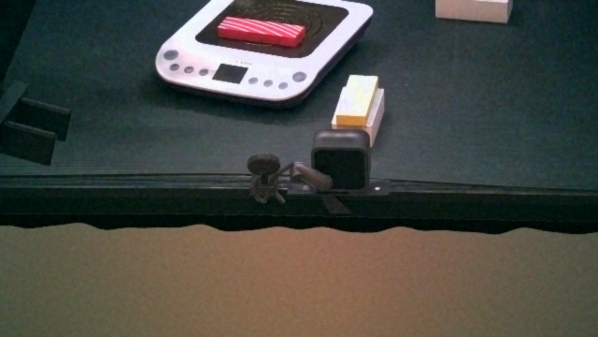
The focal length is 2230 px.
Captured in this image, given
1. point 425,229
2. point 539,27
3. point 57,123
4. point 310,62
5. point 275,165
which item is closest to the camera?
point 57,123

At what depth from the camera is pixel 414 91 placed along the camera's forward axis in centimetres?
199.3

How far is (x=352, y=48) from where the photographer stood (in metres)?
2.074

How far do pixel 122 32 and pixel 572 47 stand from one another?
424 mm

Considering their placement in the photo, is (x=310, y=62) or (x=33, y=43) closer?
(x=310, y=62)

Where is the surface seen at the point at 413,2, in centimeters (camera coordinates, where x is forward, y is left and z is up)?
(215.7, -11.1, 16.0)

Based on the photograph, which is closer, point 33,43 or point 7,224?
point 33,43

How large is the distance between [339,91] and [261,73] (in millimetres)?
77

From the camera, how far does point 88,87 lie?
202.0 cm

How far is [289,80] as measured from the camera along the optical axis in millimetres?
1955

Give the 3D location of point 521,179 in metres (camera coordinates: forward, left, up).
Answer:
(1.848, -0.184, -0.009)

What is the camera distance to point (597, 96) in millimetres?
1973

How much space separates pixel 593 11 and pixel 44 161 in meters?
0.743

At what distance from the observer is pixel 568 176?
1850 mm

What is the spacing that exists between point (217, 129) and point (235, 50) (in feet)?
0.308

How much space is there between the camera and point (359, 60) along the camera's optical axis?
2.051 m

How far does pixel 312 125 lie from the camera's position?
1.942 m
